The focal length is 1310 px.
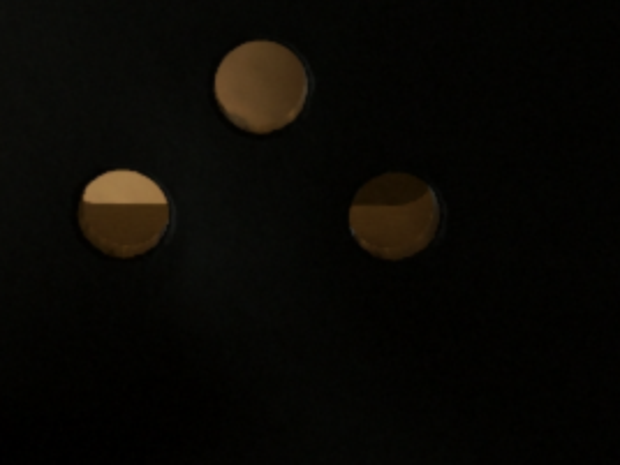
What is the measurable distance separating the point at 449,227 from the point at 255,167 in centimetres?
1.1

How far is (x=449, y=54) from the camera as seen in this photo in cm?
7.0

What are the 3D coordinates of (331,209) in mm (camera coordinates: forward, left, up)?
(72, -1, 1)

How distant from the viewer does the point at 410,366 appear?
75mm

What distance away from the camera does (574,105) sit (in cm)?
7.1

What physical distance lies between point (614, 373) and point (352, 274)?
0.02 meters

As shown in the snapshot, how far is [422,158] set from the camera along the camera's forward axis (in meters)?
0.07

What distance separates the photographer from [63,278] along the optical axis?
72 millimetres

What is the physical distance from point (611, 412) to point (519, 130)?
1.8 cm

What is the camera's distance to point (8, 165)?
70 millimetres

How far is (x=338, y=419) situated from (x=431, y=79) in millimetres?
20

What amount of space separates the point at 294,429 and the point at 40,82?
24 mm

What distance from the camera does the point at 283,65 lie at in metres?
0.14

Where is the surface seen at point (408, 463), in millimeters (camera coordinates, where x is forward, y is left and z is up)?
(76, -6, -13)

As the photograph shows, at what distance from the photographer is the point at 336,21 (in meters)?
0.07

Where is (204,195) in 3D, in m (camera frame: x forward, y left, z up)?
(0.071, 0.006, 0.002)

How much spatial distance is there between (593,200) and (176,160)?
23 mm

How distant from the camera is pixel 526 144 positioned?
0.236 feet
